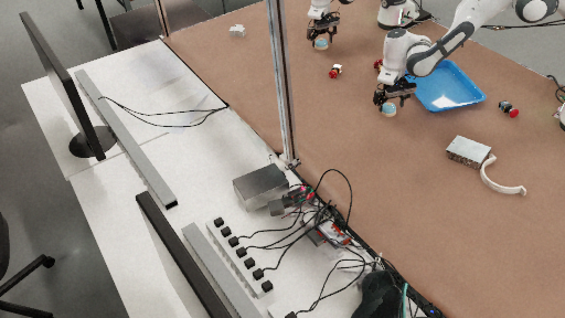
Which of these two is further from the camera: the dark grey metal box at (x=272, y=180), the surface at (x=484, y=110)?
surface at (x=484, y=110)

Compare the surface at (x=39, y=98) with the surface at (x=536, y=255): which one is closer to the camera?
surface at (x=536, y=255)

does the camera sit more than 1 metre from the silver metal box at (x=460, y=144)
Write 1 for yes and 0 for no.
1

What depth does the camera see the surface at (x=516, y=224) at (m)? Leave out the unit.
1.6

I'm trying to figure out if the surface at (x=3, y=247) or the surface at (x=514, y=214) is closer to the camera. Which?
surface at (x=514, y=214)

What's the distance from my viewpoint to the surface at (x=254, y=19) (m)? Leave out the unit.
2.7

